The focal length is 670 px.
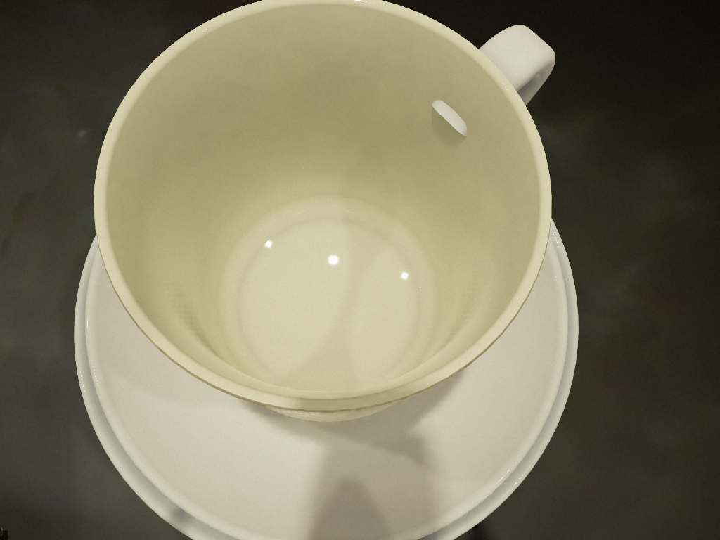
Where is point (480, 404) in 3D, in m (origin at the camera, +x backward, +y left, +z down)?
(-0.209, -0.038, 0.042)

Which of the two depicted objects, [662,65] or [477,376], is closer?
[477,376]

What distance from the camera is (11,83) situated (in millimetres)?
370

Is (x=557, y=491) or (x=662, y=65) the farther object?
(x=662, y=65)

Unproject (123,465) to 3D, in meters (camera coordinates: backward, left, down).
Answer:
(-0.196, 0.069, 0.057)

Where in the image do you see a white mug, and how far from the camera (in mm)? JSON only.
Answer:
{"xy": [305, 178], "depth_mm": 207}

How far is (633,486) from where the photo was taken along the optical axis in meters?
0.32

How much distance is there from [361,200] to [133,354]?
0.281 ft

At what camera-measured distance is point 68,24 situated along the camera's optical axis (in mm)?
382

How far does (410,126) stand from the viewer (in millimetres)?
169

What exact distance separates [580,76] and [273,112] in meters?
0.27

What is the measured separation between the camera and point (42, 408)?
0.32 m

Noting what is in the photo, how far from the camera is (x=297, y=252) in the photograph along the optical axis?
0.22 meters

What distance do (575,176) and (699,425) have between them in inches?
5.52

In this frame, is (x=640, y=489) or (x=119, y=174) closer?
(x=119, y=174)

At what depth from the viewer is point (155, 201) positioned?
147 mm

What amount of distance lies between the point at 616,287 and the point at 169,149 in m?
0.27

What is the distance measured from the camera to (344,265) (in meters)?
0.22
